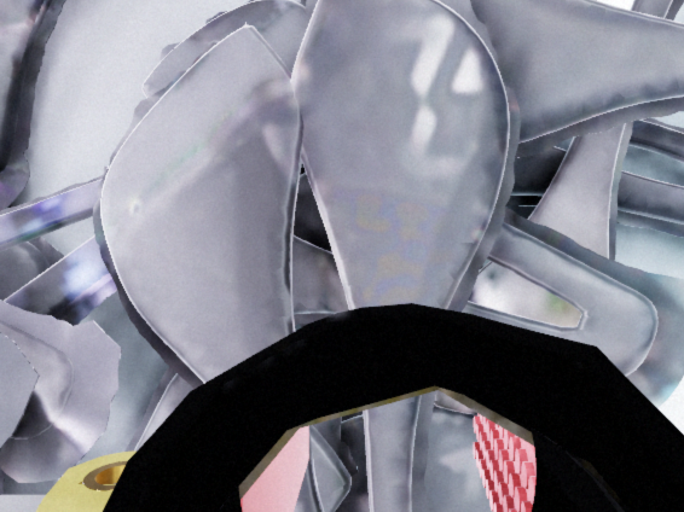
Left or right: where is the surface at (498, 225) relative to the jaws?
That's right.
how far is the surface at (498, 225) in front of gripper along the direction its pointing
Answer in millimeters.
Roughly 98 mm ahead of the tips.
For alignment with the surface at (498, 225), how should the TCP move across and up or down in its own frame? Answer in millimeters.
Go 39 mm right and 31 mm up.
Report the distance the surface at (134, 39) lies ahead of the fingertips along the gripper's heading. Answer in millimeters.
Looks like 188 mm.
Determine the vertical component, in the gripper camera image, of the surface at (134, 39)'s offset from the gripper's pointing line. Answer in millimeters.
Moving 117 mm up aligns it.
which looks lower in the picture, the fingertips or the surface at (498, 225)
In the picture, the fingertips appear lower than the surface at (498, 225).
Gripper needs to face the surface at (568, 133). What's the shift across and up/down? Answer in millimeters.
Slide 66 mm right and 64 mm up.
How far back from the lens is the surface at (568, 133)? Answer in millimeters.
227 mm.
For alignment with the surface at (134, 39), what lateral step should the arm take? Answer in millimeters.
124 mm left.
